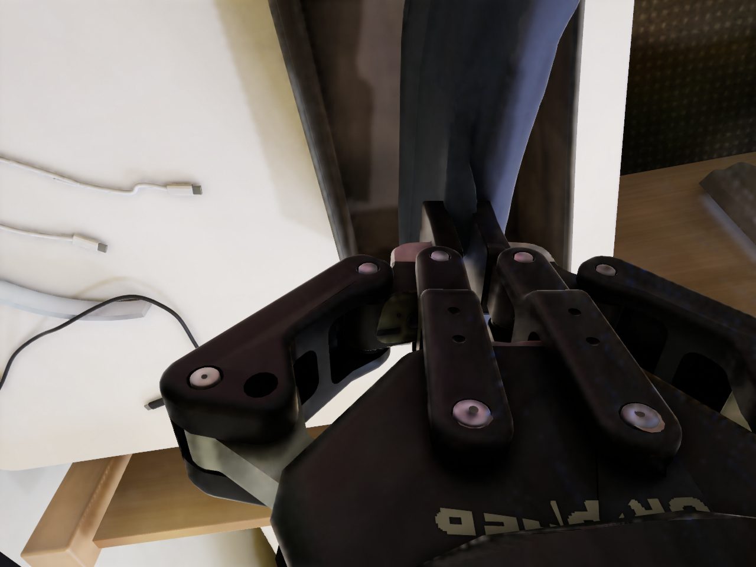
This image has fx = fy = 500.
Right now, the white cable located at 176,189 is 311 mm from the gripper tips.
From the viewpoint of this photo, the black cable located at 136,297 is 444 mm away.
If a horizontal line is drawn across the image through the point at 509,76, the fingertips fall below it.
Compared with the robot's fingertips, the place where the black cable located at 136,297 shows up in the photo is lower.
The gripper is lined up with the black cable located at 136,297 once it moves 237 mm left and 170 mm down.
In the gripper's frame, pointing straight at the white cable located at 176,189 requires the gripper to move down.
